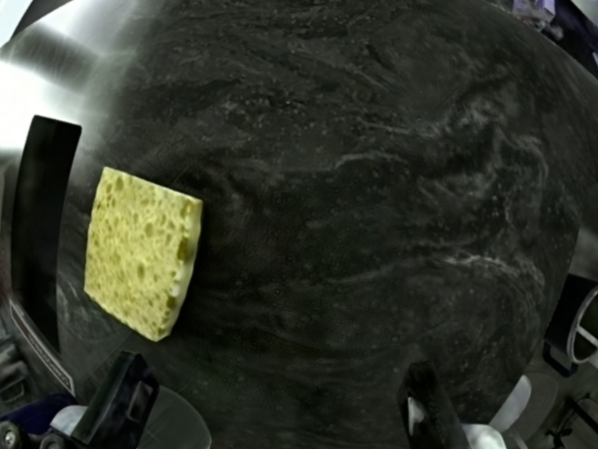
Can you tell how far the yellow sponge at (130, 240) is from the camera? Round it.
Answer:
~5 inches.
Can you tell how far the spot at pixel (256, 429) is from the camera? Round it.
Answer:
~5 inches.
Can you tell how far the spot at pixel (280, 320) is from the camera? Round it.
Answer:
~5 inches.
